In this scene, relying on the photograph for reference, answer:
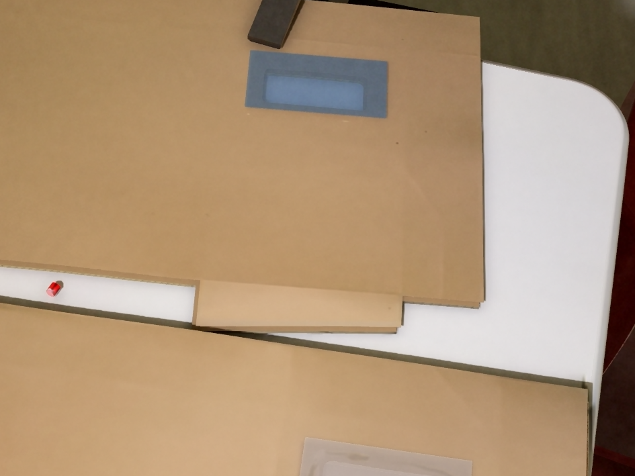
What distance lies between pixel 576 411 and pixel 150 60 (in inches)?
14.83

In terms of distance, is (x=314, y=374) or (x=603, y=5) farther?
(x=603, y=5)

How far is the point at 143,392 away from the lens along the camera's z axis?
83.0 centimetres

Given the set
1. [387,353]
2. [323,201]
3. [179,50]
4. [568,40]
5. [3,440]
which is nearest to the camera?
[3,440]

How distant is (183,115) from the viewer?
3.177 ft

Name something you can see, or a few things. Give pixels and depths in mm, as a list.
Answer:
- blue rectangular sheet [281, 74]: 993 mm

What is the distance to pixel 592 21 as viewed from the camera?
7.051 ft

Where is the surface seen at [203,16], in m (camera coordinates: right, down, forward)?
(-0.080, -0.155, 1.025)

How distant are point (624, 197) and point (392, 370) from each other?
1.864ft

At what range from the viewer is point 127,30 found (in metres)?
1.011

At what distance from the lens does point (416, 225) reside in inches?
36.52

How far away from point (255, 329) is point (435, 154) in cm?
18.4

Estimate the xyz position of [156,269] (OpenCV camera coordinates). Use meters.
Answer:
(-0.098, 0.019, 0.892)

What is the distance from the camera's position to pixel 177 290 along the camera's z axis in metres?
0.890

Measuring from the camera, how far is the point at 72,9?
1.019 m

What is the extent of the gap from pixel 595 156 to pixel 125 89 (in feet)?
1.043

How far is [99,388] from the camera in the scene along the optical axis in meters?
0.829

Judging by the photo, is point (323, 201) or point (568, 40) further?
point (568, 40)
